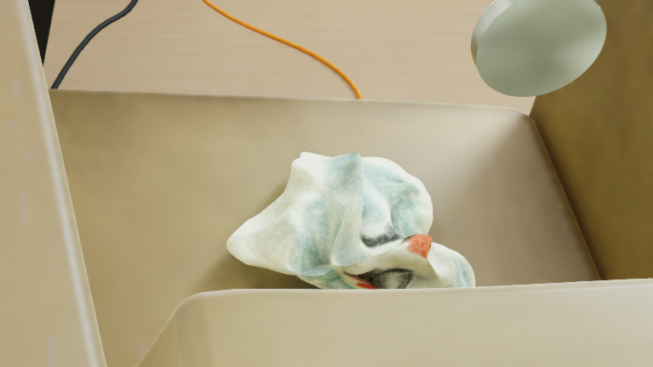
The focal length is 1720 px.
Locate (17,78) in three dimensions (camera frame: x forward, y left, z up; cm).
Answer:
(118.7, 21.3, 7.2)

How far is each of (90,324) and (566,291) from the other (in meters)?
0.296

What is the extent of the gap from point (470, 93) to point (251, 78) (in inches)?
13.03

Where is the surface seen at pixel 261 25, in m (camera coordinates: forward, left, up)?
(2.511, 0.095, 0.231)

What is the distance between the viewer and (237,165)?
153.6 centimetres

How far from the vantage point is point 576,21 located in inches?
24.60

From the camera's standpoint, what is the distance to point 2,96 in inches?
45.99

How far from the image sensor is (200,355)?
2.746 ft

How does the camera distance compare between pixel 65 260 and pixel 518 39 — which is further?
pixel 65 260

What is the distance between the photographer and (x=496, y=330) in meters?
0.884

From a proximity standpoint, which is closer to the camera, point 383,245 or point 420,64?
point 383,245

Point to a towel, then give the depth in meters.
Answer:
(367, 234), 1.435 meters

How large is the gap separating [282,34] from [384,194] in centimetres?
105.9

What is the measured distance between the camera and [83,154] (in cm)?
150.2

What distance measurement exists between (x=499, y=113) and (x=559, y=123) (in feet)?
0.208

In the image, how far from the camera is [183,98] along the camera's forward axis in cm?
159.3

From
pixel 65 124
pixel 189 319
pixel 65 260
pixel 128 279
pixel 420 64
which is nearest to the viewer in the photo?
pixel 189 319

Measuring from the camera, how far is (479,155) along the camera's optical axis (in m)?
1.644
